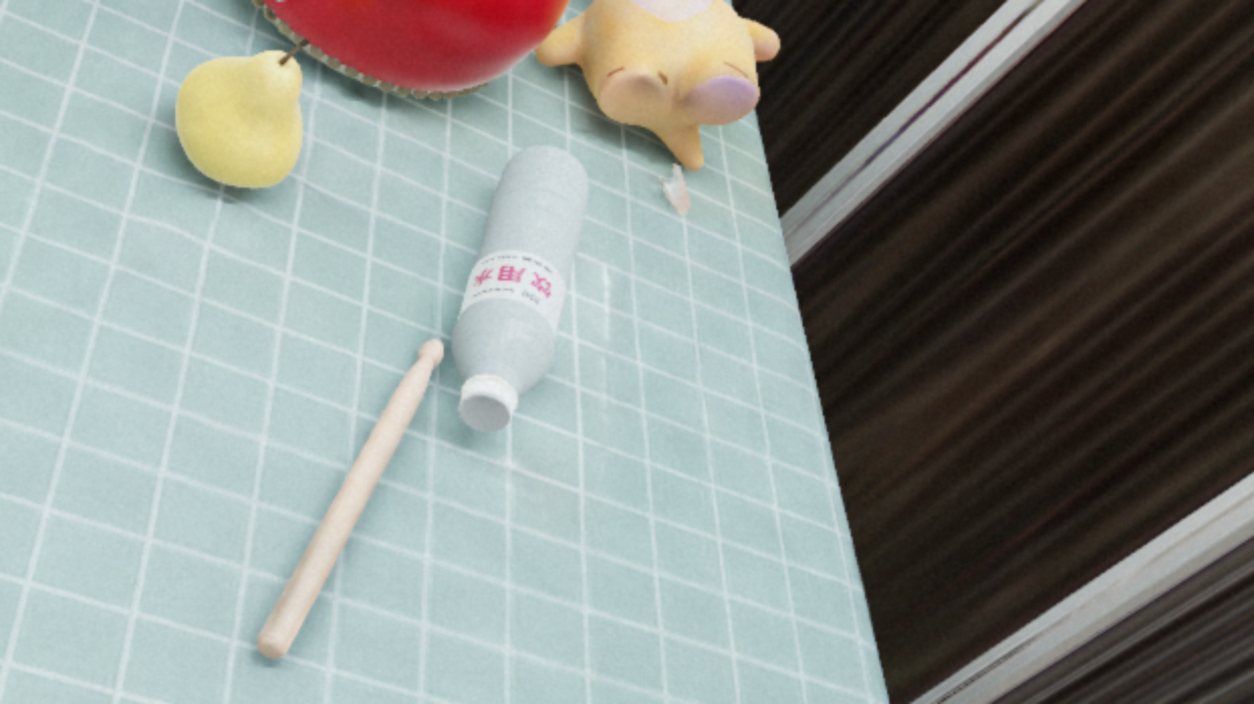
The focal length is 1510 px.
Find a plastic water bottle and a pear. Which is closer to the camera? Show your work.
Plastic water bottle: at (527, 206), depth: about 92.4 cm
Pear: at (251, 95), depth: about 82.6 cm
Compare the depths: 82.6 < 92.4
Closer: pear
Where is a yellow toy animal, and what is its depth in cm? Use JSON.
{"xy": [704, 63], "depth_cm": 106.6}
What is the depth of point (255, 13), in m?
0.992
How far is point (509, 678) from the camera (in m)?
0.767
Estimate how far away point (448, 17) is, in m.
0.941
